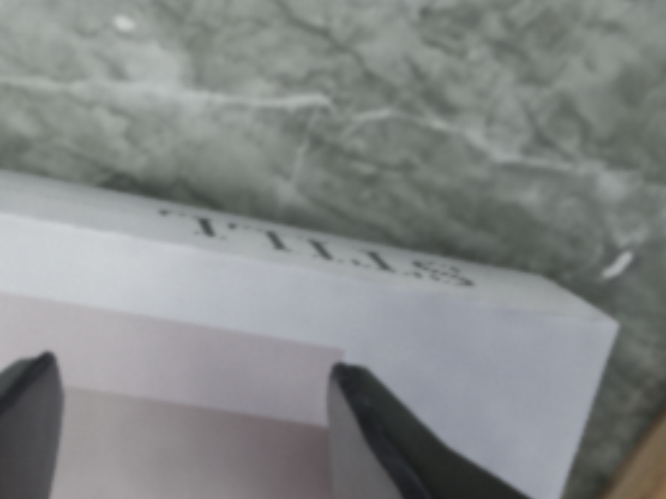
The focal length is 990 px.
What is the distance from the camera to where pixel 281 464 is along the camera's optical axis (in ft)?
0.655

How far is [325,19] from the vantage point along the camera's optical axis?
0.217m

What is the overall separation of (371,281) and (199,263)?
34 mm

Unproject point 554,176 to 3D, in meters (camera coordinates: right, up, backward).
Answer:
(0.050, 0.017, -0.239)

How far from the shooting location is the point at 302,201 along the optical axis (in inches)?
8.92

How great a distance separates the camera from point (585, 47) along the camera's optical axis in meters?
0.232

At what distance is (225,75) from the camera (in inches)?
8.46

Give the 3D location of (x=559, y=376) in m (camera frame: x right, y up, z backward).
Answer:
(0.046, -0.026, -0.210)

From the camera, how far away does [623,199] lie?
0.802 feet

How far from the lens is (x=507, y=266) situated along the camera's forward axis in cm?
24.3

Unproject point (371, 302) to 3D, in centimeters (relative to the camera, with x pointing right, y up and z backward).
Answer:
(0.7, -1.0, -19.5)

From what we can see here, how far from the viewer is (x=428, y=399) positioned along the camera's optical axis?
20.4 cm

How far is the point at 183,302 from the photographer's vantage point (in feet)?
0.611
